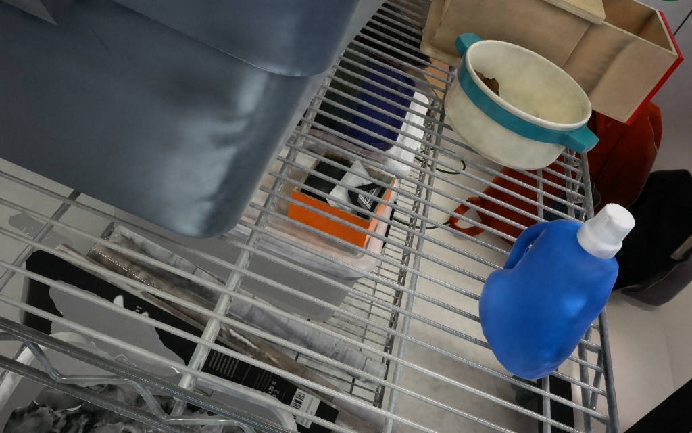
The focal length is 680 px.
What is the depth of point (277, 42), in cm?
30.5
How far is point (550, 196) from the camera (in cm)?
60.7
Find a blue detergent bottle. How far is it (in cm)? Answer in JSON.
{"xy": [528, 310], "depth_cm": 41.3}
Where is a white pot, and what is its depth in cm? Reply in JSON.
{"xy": [528, 124], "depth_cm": 56.9}
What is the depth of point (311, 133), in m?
1.247
